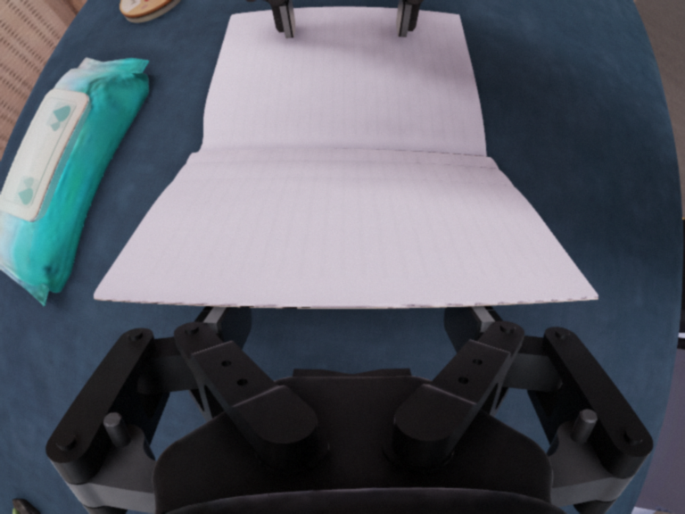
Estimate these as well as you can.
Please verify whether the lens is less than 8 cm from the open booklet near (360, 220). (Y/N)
N
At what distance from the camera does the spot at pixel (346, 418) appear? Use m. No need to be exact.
Estimated at 0.07 m.
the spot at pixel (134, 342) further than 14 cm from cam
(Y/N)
N
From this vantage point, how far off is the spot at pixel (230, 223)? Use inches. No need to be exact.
It's roughly 6 in from the lens.
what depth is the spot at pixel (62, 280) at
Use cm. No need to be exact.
22 cm.
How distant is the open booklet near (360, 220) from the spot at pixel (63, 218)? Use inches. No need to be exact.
About 9 in, straight-line.
